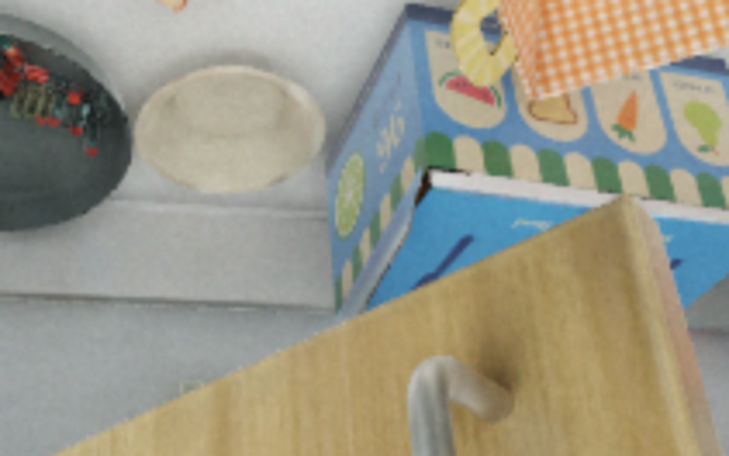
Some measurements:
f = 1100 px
Q: Tell me how far into the scene the point at (146, 43) sits, measured from the camera. Report lengths in m.
A: About 0.872 m.
Q: What is the depth value of the point at (215, 174) in m?
A: About 0.968 m.
Q: How distant is the point at (143, 8) from the point at (215, 174) in m?
A: About 0.178 m.
